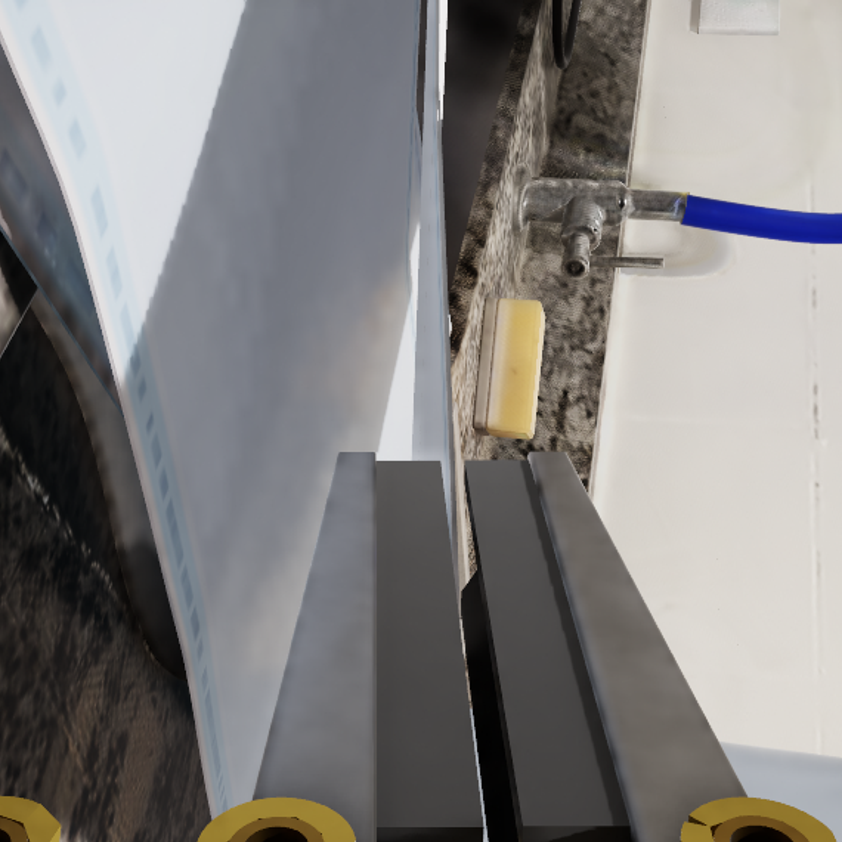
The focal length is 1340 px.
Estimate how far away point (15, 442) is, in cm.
23.1
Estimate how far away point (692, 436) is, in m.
0.86
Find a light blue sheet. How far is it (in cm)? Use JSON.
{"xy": [440, 405], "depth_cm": 17.8}
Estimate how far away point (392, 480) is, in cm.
15.0
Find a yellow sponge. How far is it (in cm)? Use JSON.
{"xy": [501, 408], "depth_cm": 78.1}
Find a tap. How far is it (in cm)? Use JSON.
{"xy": [559, 201], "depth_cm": 89.2}
